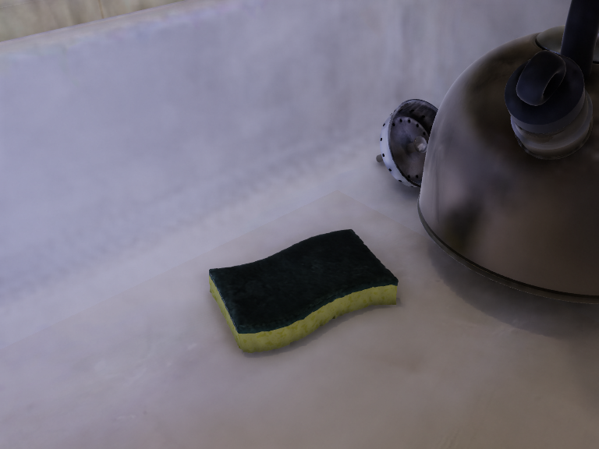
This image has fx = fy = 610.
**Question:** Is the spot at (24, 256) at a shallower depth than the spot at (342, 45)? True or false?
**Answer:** true

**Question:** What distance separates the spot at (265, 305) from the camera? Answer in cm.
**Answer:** The spot at (265, 305) sits about 38.3 cm away.

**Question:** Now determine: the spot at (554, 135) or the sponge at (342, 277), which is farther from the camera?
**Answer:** That would be the sponge at (342, 277).

